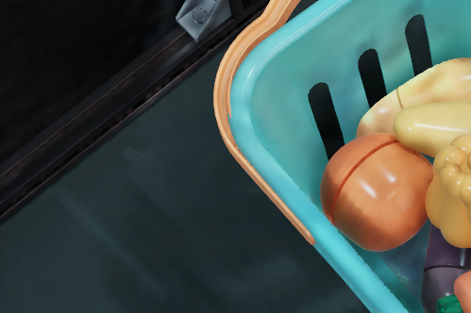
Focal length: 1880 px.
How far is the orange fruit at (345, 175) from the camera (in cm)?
96.0
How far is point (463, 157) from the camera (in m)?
0.923
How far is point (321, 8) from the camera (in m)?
0.919
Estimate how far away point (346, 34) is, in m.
0.939
